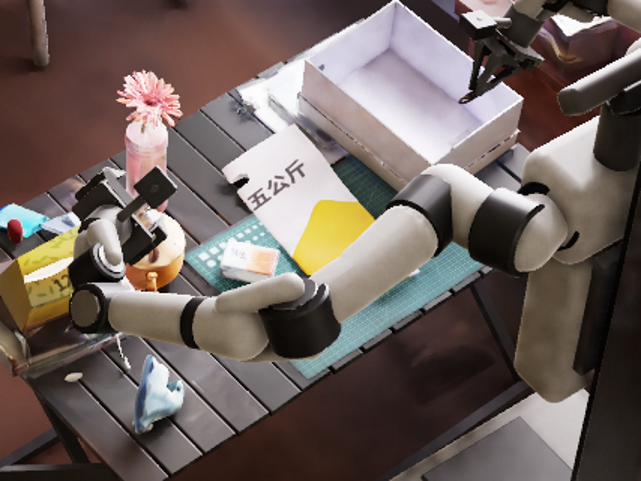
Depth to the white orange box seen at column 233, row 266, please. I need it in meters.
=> approx. 3.11 m
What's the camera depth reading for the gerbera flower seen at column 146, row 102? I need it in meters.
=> approx. 3.05 m
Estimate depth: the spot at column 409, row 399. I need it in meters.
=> approx. 3.58 m
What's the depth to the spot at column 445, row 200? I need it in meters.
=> approx. 2.57 m
